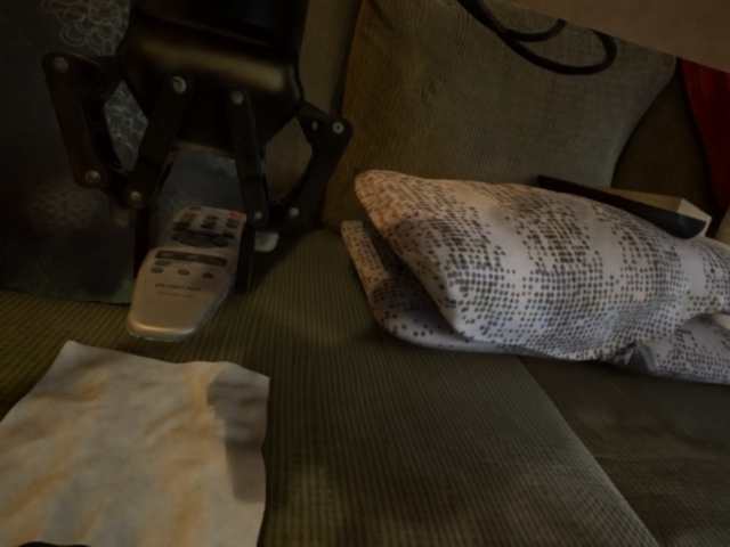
What depth does the camera see the silver remote at (170, 310) at in cm? Roughly is fine.
Answer: 18 centimeters.
Where along the depth axis is the surface at (139, 177), counting from the camera in cm? Roughly is fine.
Answer: 21 centimeters.
Is it the surface at (406, 33) or the surface at (88, 228) that's closer to the camera?
Answer: The surface at (88, 228).
Estimate the distance between the camera and the surface at (323, 370). In cm, please. Roughly is fine.
Answer: 40 centimeters.
